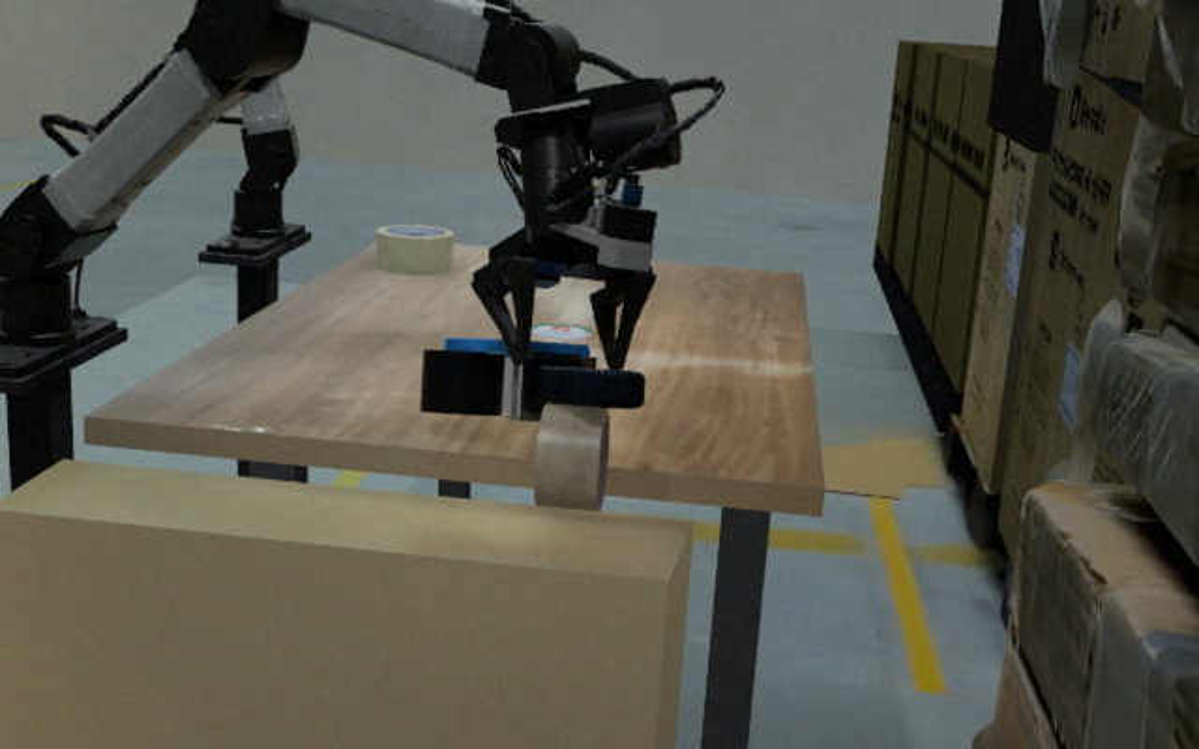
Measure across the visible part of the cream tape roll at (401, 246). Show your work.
Real size ≈ 9.7 cm
Opposite edges: (377, 249), (452, 249)
Apparent size = 452 - 377 = 75 px
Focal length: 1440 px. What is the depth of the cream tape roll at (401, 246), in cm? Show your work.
Distance = focal length · real size / apparent size = 1440 · 9.7 / 75 = 186.2 cm
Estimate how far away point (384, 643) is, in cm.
101.4
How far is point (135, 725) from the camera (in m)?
1.057
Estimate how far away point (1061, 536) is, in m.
1.223
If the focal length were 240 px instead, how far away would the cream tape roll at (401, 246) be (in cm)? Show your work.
Distance = focal length · real size / apparent size = 240 · 9.7 / 75 = 31.0 cm
